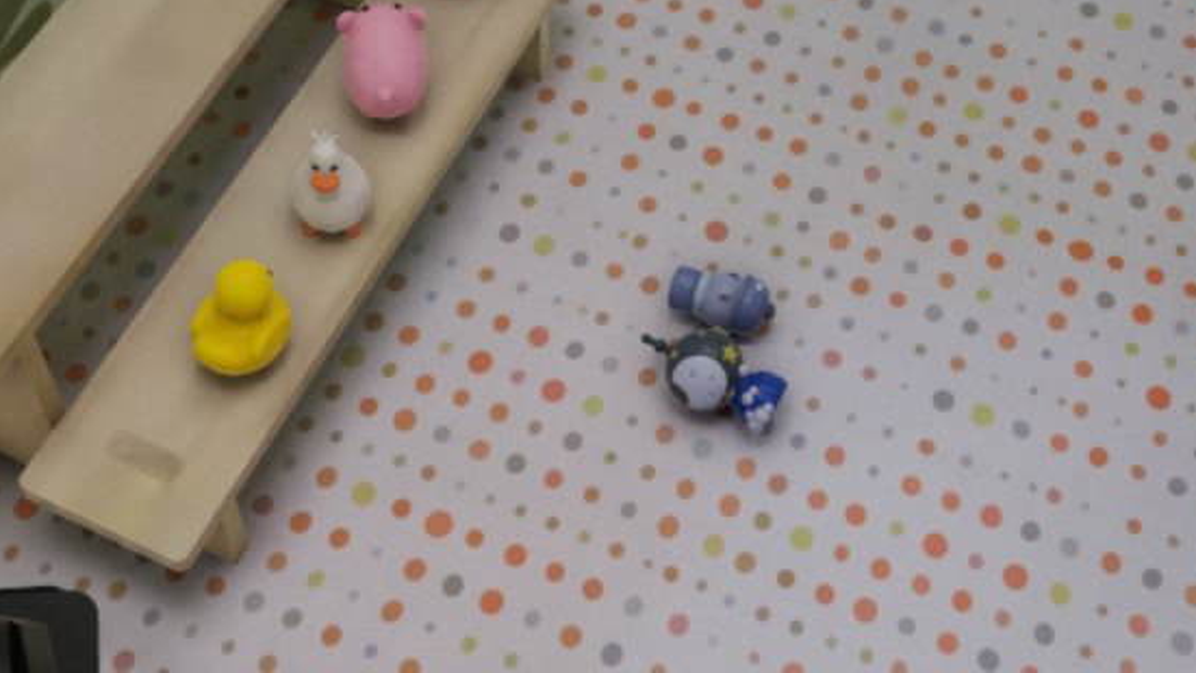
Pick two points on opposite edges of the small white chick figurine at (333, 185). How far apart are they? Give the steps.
True span ≈ 2.7 cm
Opposite edges: (293, 185), (368, 185)
Span in pixels = 368 − 293 = 75 px
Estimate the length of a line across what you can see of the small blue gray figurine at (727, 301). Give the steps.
True span ≈ 4.1 cm
Opposite edges: (669, 294), (774, 307)
Span in pixels = √((774 − 669)² + (307 − 294)²) = 106 px
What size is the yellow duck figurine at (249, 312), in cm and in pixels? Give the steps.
True span ≈ 3.7 cm
Opposite edges: (216, 371), (271, 274)
Span in pixels = √((271 − 216)² + (371 − 274)²) = 112 px
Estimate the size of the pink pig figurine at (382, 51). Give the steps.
True span ≈ 4.3 cm
Opposite edges: (382, 4), (382, 116)
Span in pixels = 116 − 4 = 112 px
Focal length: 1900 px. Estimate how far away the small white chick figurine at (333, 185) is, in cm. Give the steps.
Distance = focal length × true span ÷ span in pixels = 1900 × 2.7 ÷ 75 = 68.4 cm
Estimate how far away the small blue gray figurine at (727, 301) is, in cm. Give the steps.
Distance = focal length × true span ÷ span in pixels = 1900 × 4.1 ÷ 106 = 73.5 cm
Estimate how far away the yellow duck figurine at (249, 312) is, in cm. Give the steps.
Distance = focal length × true span ÷ span in pixels = 1900 × 3.7 ÷ 112 = 62.8 cm
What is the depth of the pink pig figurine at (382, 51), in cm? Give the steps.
Distance = focal length × true span ÷ span in pixels = 1900 × 4.3 ÷ 112 = 72.9 cm
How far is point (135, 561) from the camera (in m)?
0.679
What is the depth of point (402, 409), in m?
0.718
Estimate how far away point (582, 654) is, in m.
0.664
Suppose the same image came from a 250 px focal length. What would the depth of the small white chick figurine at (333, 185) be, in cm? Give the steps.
Distance = focal length × true span ÷ span in pixels = 250 × 2.7 ÷ 75 = 9.0 cm
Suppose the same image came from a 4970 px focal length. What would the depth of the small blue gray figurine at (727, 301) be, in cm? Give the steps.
Distance = focal length × true span ÷ span in pixels = 4970 × 4.1 ÷ 106 = 192.2 cm
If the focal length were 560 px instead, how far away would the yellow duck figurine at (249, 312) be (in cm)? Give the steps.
Distance = focal length × true span ÷ span in pixels = 560 × 3.7 ÷ 112 = 18.5 cm
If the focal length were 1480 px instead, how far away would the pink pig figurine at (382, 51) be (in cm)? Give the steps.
Distance = focal length × true span ÷ span in pixels = 1480 × 4.3 ÷ 112 = 56.8 cm
